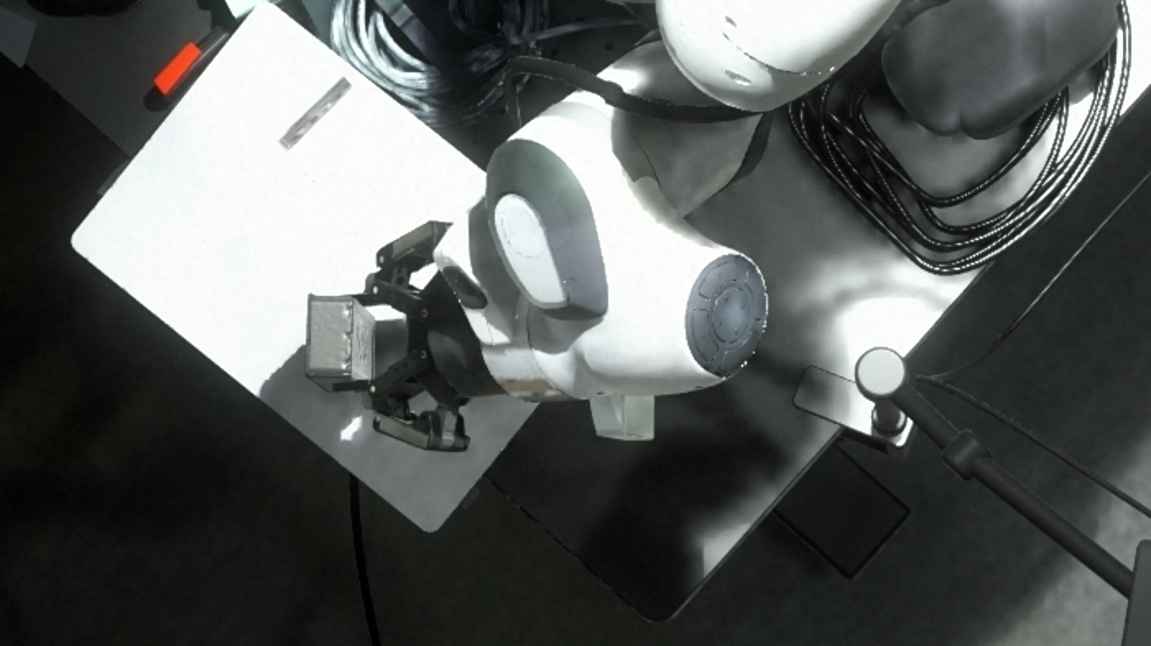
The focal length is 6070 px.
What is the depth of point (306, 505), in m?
4.745
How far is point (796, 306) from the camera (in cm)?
383.8
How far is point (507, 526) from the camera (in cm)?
473.0
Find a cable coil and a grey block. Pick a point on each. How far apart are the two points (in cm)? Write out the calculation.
Cable coil: pixel (1030, 217), depth ≈ 382.9 cm
Grey block: pixel (332, 337), depth ≈ 366.1 cm
Gap across the image ≈ 44.0 cm
Depth gap = 382.9 - 366.1 = 16.8 cm
Distance = √(gap across the image² + depth gap²) = √(44.0² + 16.8²) = 47.1 cm
